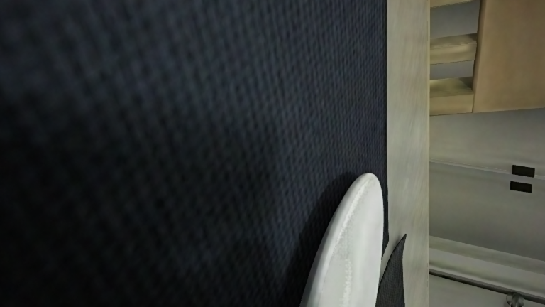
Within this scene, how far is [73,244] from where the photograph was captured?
0.247 feet

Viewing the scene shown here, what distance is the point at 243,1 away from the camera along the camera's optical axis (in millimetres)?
110

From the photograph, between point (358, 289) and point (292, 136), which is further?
point (358, 289)

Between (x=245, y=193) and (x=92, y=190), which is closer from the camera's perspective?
(x=92, y=190)

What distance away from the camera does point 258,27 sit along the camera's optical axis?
118 mm

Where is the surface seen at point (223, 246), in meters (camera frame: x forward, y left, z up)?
(0.119, 0.013, -0.025)

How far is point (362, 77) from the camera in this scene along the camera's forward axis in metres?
0.209

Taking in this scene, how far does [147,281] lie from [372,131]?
0.174 meters

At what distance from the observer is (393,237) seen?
0.366 metres

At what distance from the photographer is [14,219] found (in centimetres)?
6.5

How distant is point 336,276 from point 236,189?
0.097 m

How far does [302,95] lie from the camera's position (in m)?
0.151

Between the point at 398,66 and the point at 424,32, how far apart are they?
0.083 meters

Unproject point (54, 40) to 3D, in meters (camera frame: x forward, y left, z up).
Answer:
(0.066, 0.032, 0.017)

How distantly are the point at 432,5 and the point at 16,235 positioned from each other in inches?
17.67

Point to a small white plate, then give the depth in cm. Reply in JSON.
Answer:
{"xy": [332, 268], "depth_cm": 18.9}

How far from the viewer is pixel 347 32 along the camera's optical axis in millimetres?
181

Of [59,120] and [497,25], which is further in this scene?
[497,25]
